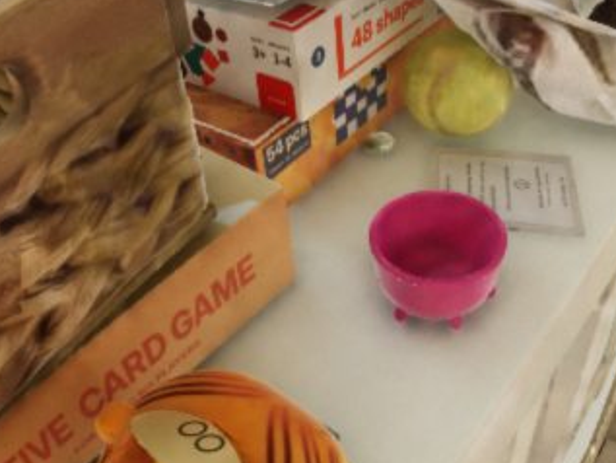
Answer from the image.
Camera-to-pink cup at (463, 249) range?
346 millimeters.
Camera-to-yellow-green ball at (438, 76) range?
385 millimeters.
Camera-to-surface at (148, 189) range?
256 millimeters.
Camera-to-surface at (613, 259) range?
397 millimeters.
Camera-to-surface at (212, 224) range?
302 millimeters.
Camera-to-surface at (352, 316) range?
334 millimeters.
